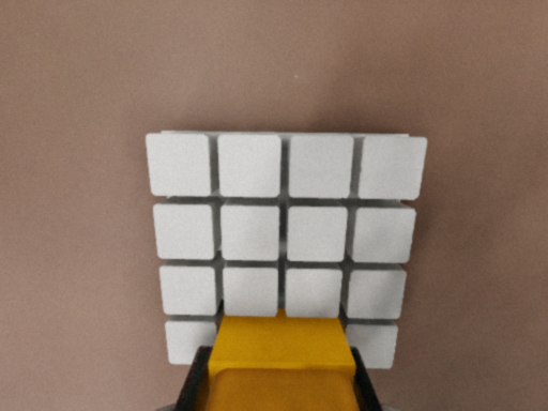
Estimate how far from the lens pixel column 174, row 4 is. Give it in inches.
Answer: 4.6
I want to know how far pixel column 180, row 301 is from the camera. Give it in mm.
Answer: 127
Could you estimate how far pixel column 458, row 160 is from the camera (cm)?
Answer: 13.4
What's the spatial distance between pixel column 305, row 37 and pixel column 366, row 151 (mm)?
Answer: 65
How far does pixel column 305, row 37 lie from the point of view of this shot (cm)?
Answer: 12.1
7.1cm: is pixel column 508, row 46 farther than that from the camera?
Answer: Yes.
